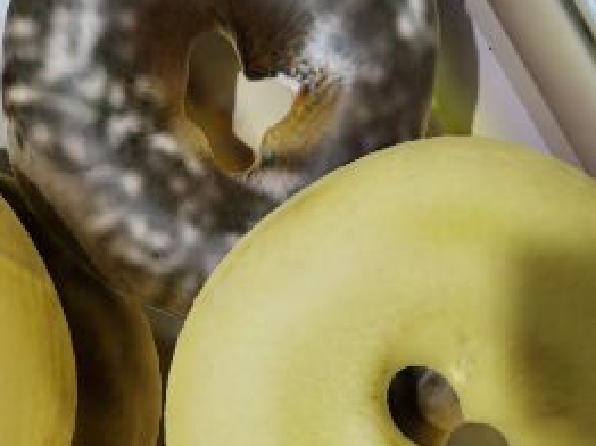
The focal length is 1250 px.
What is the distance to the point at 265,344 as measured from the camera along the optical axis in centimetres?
16.5

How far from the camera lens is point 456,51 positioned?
21.5 cm

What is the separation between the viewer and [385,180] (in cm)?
16.5

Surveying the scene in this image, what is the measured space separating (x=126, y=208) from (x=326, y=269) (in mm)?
42

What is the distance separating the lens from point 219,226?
0.191 meters

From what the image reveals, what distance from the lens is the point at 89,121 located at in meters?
0.193

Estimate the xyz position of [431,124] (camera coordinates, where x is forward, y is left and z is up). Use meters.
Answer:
(0.217, -0.023, 0.017)

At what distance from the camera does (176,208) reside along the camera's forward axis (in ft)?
0.630

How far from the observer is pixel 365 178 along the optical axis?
166 millimetres

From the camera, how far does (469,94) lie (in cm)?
21.5

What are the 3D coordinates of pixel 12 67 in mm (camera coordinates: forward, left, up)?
(197, 42, 23)

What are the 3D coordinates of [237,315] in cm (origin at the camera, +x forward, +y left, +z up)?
(16.7, 0.8, -1.2)

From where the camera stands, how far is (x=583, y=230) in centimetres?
16.3
